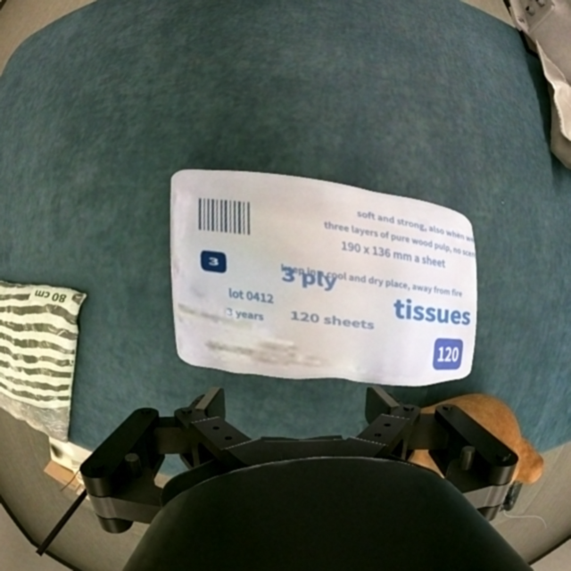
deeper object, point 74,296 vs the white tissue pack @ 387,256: Point 74,296.
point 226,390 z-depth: 26.1 centimeters.
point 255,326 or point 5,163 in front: Point 255,326.
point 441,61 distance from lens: 21.1 centimeters.
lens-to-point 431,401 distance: 25.8 centimeters.
